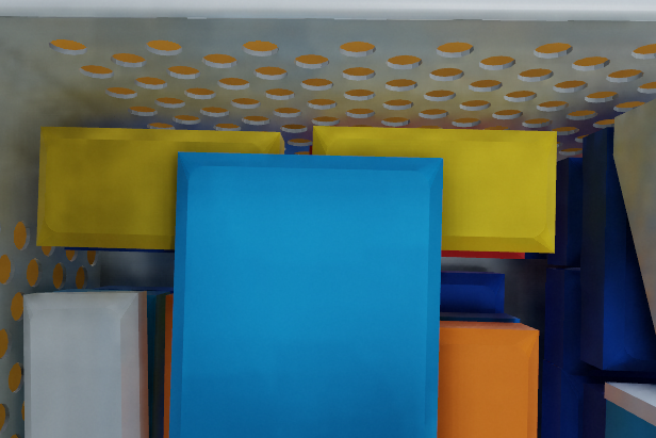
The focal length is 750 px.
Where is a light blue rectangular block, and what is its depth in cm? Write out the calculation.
Position in the image: (298, 261)
Endpoints: (171, 343), (438, 349)
Size in the image = sqrt((438 - 171)^2 + (349 - 343)^2) = 267 px
Physical size: about 6.4 cm
Distance = focal length * physical size / size in the image = 750 * 6.4 / 267 = 18.0 cm
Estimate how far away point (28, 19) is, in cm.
15.7
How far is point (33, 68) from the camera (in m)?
0.18
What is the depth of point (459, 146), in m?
0.19
